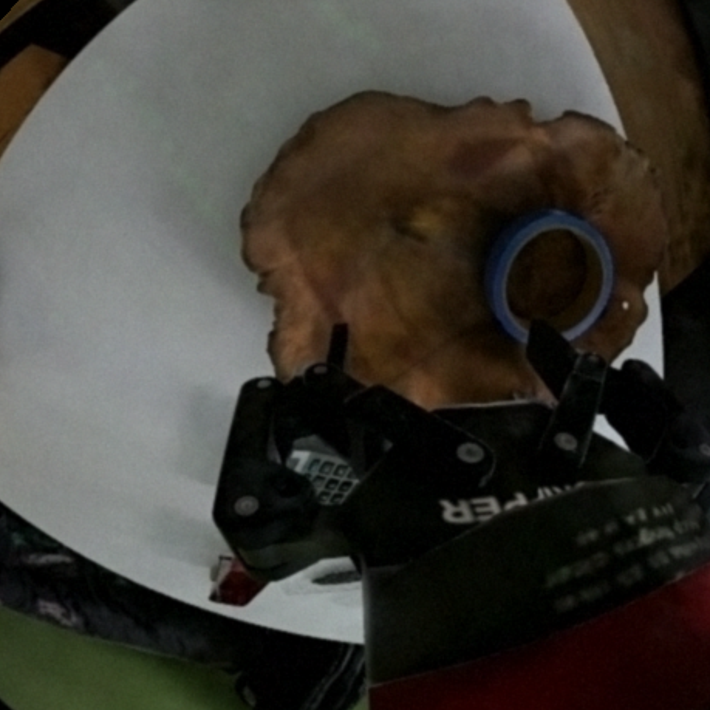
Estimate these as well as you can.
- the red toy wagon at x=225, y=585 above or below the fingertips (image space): below
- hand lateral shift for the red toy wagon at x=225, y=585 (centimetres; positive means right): -22
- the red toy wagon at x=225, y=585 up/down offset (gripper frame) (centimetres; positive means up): -33
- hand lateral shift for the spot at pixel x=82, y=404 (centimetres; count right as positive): -27
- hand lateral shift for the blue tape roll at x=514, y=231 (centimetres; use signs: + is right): 6
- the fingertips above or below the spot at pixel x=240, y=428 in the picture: above
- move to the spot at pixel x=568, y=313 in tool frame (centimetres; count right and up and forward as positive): (12, -2, 7)
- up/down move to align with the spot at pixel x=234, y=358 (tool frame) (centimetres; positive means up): -4
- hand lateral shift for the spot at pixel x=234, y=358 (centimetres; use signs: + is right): -13
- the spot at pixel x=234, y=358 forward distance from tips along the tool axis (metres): 0.05
